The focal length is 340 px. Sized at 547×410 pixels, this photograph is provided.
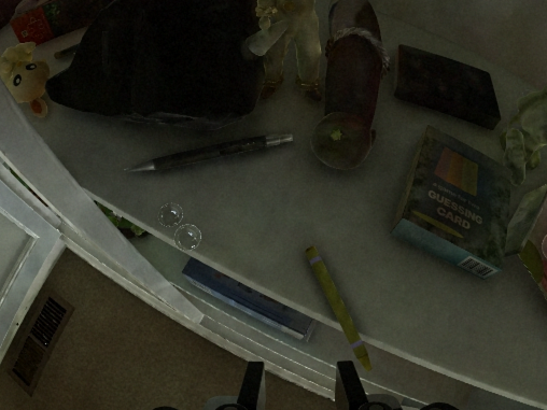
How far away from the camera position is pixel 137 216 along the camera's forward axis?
0.241 m

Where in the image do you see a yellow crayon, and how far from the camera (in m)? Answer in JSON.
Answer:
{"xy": [333, 295], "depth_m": 0.207}

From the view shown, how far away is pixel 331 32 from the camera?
12.31 inches

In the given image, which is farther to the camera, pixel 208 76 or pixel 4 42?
pixel 4 42

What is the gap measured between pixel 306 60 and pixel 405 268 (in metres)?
0.182

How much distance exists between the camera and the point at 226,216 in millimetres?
242

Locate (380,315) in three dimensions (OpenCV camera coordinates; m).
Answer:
(0.071, 0.074, 0.207)

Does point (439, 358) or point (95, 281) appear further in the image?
point (95, 281)

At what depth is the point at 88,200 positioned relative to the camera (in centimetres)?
27.1

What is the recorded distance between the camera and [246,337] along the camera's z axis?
0.734m

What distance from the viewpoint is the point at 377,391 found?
666 mm

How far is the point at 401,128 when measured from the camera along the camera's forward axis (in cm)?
28.8

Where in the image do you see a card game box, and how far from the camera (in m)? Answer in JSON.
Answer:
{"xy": [448, 223], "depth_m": 0.210}

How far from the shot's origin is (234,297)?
0.434 metres

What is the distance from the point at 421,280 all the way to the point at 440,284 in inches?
0.64

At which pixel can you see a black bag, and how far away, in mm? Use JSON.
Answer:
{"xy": [131, 69], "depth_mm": 225}

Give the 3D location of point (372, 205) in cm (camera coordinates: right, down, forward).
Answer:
(7.5, 0.0, 24.8)

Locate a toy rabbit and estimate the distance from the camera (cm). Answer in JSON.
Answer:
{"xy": [23, 76], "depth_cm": 27.4}

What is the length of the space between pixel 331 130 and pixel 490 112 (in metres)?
0.190

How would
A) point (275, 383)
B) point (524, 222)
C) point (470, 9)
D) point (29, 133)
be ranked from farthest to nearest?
point (275, 383) → point (470, 9) → point (524, 222) → point (29, 133)

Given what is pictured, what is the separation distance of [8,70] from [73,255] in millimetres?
798
